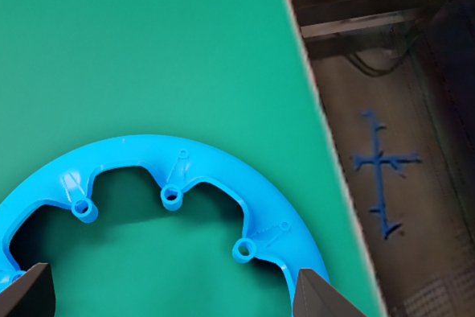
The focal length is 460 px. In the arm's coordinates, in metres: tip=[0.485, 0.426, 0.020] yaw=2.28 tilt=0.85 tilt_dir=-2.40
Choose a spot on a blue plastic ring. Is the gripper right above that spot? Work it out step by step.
Blue plastic ring: pixel (174, 164)
Where the gripper would land: (182, 295)
Gap right in the image: about -0.003 m
Gap up in the image: about 0.049 m
Image right, in the arm's axes = (cos(yaw), sin(yaw)) = (cos(2.28), sin(2.28)) = (-0.651, 0.759)
Image up, in the arm's axes = (-sin(yaw), cos(yaw)) = (-0.759, -0.651)
Move = gap right * image right + gap up * image up = -0.003 * (-0.651, 0.759) + 0.049 * (-0.759, -0.651) = (-0.035, -0.034) m
Target = tip + move = (0.485, 0.426) + (-0.035, -0.034) = (0.450, 0.392) m
Distance to move = sqrt((-0.035)^2 + (-0.034)^2) = 0.049 m
Lined up (within 0.02 m)? 0.049 >= 0.02, so no
